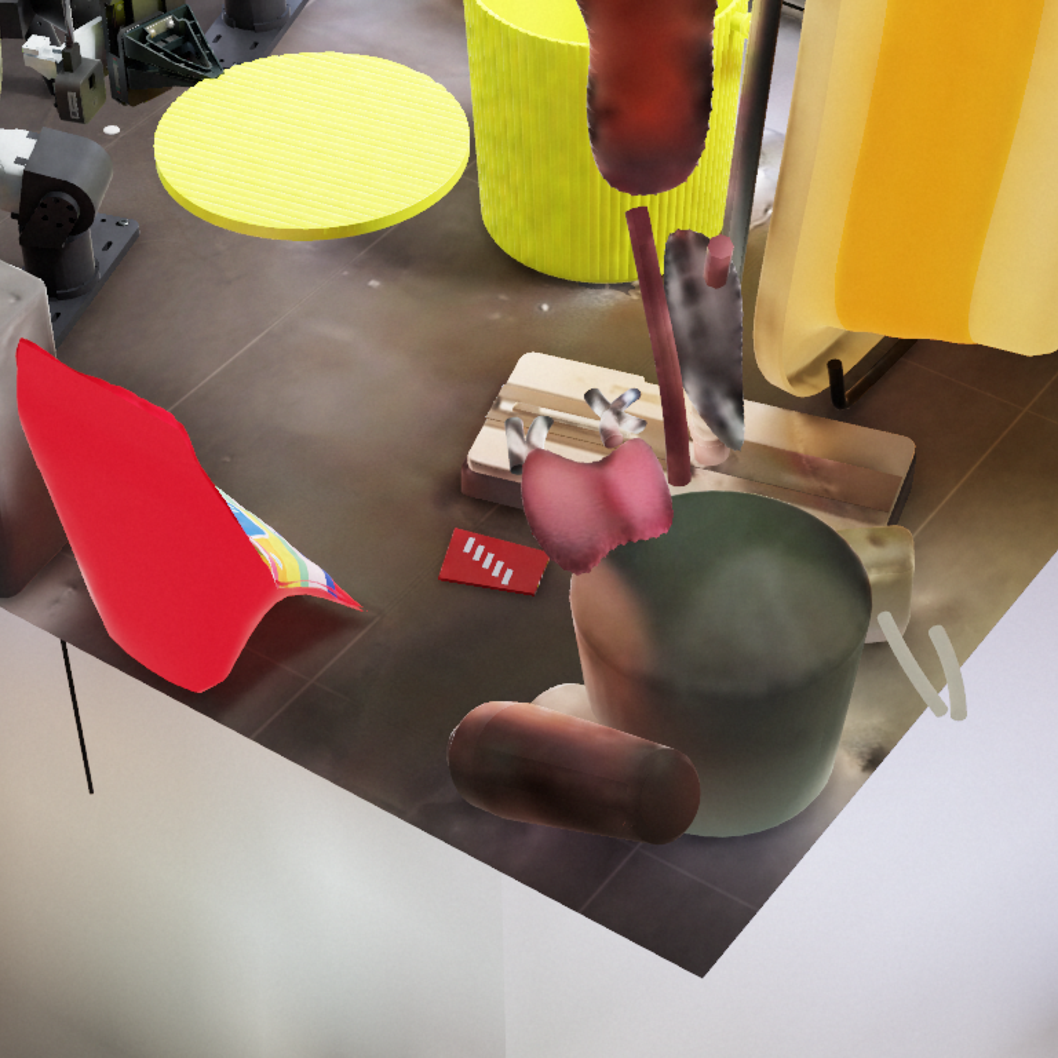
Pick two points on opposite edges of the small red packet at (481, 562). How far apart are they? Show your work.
Physical span: about 8.3 cm
Edge pixels: (446, 553), (541, 578)
Apparent span = sqrt((541 - 446)^2 + (578 - 553)^2) = 98 px
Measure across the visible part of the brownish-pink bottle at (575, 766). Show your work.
Physical span: about 7.9 cm
Edge pixels: (560, 827), (587, 720)
Apparent span = sqrt((587 - 560)^2 + (827 - 720)^2) = 110 px
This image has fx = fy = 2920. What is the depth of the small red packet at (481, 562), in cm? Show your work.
Distance from the camera = focal length * physical span / apparent span = 2920 * 8.3 / 98 = 247.3 cm
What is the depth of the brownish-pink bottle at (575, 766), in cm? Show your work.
Distance from the camera = focal length * physical span / apparent span = 2920 * 7.9 / 110 = 209.7 cm
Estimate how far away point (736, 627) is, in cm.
209.5
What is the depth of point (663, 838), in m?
2.040
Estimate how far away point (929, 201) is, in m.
2.277
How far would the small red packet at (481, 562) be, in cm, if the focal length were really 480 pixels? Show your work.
Distance from the camera = focal length * physical span / apparent span = 480 * 8.3 / 98 = 40.7 cm
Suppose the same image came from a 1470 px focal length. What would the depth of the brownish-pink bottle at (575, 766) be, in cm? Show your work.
Distance from the camera = focal length * physical span / apparent span = 1470 * 7.9 / 110 = 105.6 cm
